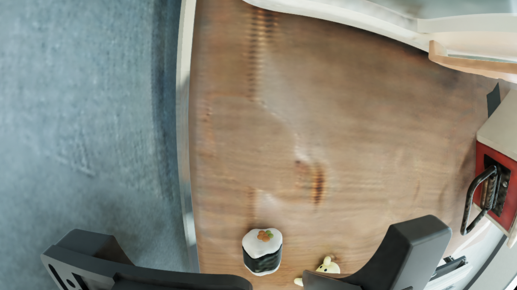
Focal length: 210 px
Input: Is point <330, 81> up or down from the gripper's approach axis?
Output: up
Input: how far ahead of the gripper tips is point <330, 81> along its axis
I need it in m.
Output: 0.031
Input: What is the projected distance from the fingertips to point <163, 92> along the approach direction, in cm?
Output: 4.8
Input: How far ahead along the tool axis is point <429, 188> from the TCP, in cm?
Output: 4.4
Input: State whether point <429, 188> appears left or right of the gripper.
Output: right
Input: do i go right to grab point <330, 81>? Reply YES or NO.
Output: YES
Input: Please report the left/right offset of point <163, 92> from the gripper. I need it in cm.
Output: 7.2 to the left
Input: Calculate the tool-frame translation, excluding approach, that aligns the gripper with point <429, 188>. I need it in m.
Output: 0.188 to the right, then 0.044 up
